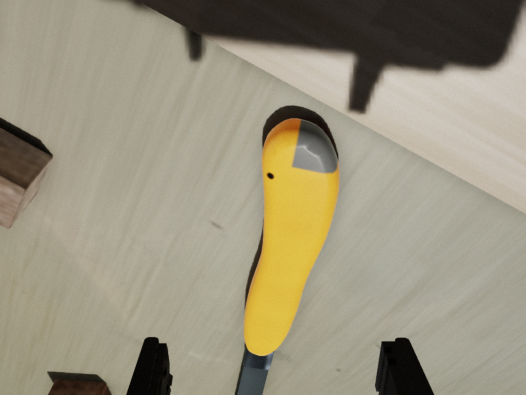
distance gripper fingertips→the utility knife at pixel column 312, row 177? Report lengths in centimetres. around 10.0 centimetres
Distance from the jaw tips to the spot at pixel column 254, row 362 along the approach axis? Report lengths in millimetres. around 129 millimetres
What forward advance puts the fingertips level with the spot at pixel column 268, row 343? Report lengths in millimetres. around 118 millimetres
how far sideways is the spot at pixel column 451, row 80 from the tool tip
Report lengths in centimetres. 6.5 centimetres to the right
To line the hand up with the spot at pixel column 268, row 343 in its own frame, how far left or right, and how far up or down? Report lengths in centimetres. 0.4 centimetres to the right and 10.7 centimetres down
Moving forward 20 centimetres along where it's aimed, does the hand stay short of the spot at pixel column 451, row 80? no
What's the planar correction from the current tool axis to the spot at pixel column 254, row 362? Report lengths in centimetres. 0.4 centimetres to the left and 13.2 centimetres down
